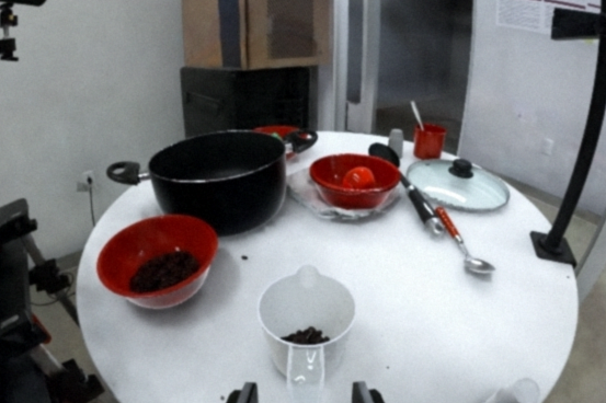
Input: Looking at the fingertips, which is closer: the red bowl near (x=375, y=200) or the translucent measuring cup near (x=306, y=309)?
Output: translucent measuring cup
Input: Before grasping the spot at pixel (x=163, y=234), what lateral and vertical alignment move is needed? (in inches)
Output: left by 8.1, up by 2.9
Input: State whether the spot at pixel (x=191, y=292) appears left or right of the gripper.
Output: left
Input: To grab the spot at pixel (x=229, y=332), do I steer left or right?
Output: left
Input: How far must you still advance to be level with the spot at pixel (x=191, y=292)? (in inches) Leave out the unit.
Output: 6.7
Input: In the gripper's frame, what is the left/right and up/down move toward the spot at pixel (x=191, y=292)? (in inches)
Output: left by 5.2, up by 0.5
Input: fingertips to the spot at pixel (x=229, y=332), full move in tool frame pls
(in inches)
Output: left by 3.2, down by 1.0, forward by 6.1
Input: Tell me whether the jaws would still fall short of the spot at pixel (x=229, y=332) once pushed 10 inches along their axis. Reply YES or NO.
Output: NO
